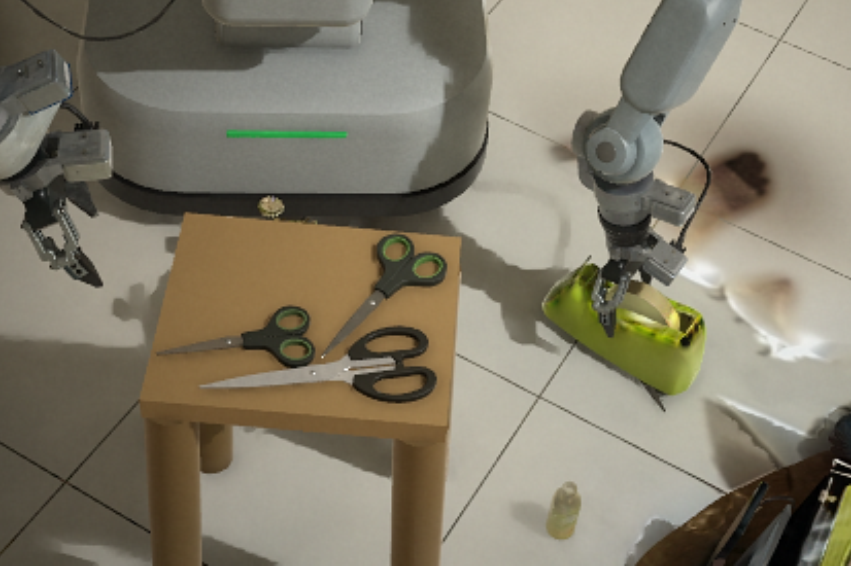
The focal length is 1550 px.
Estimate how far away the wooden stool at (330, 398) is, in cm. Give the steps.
True size ≈ 29.8 cm
Edge pixels: (142, 387), (453, 406)
Apparent size = √((453 - 142)² + (406 - 387)²) = 312 px
Depth = focal length · true size / apparent size = 1550 · 29.8 / 312 = 148.0 cm
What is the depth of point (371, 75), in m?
2.095
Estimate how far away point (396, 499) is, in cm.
158.5
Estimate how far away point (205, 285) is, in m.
1.577
